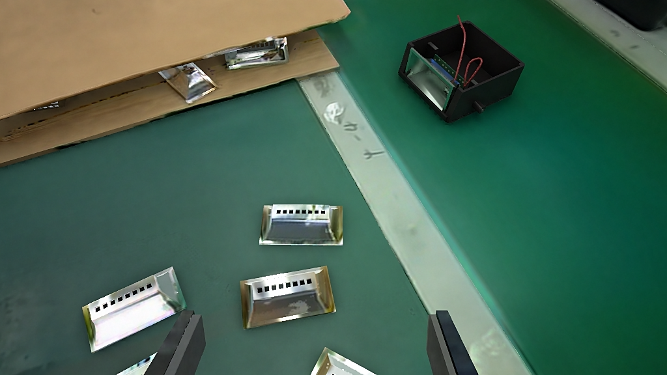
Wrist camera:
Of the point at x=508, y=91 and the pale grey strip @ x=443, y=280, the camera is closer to the pale grey strip @ x=443, y=280.
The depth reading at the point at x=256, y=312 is 0.281 meters.
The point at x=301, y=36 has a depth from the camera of 0.461 meters.
